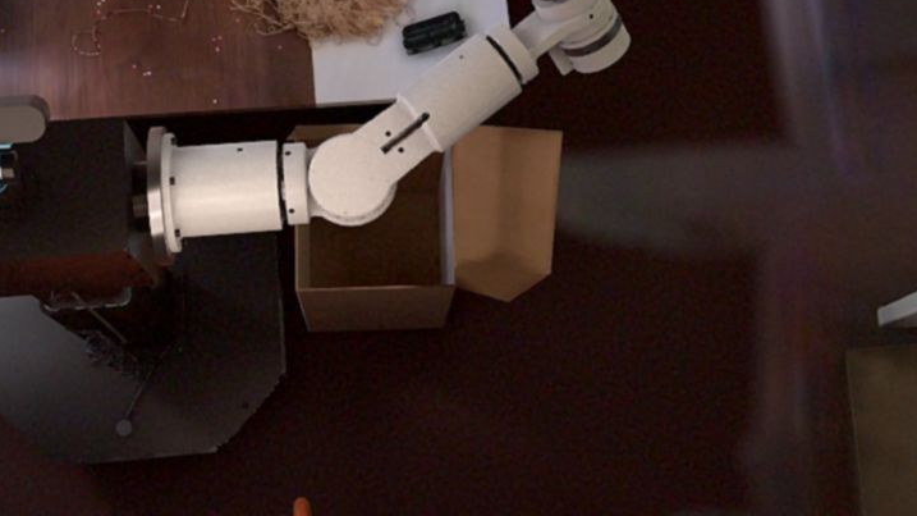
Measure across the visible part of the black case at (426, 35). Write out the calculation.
True span ~ 11.2 cm
Opposite edges: (403, 43), (465, 23)
Span in the image = sqrt((465 - 403)**2 + (43 - 23)**2) = 65 px
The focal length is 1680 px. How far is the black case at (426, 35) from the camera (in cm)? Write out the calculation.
Distance = focal length * true span / span in the image = 1680 * 11.2 / 65 = 289.5 cm
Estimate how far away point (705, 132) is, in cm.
354.8
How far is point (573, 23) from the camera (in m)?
2.114
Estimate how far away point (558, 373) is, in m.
3.386
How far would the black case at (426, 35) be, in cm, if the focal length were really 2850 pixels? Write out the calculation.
Distance = focal length * true span / span in the image = 2850 * 11.2 / 65 = 491.1 cm
